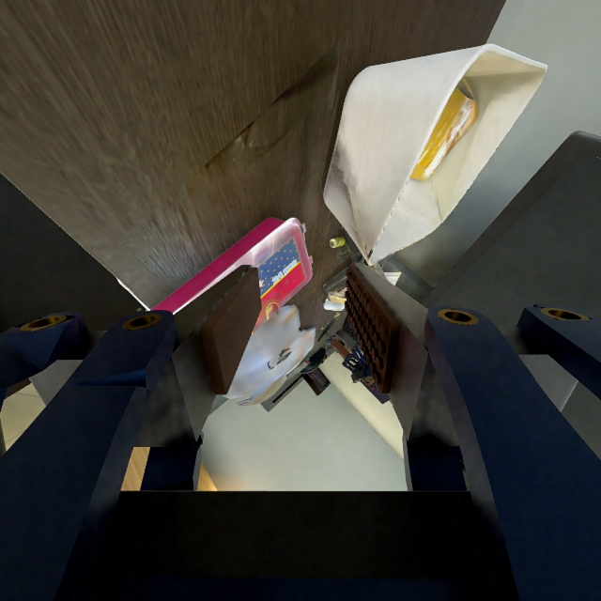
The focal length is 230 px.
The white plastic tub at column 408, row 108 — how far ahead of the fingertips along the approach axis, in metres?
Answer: 0.075 metres in the pointing direction.
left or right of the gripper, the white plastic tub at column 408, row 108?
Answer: Right, judging by the image.
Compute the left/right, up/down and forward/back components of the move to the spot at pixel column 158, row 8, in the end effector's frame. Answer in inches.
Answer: Measured from the fingertips in the tool frame, the spot at pixel column 158, row 8 lies 2.4 inches to the left, 4.3 inches up and 1.5 inches forward.
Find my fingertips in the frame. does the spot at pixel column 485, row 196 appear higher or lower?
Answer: In the frame, the spot at pixel column 485, row 196 appears higher than the fingertips.
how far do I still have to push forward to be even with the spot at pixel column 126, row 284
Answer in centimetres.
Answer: 5.8 centimetres or so.
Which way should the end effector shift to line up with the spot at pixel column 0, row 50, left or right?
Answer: Left, judging by the image.
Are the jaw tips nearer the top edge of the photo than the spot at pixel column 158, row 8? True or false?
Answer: False.
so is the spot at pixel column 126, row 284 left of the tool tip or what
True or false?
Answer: true
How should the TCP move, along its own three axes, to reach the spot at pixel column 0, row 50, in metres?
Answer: Go 0.104 metres to the left, 0.084 metres up and 0.008 metres forward.
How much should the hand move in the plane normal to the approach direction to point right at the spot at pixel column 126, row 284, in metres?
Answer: To center the spot at pixel column 126, row 284 on the tool axis, the gripper moves 0.127 metres to the left and 0.018 metres down.
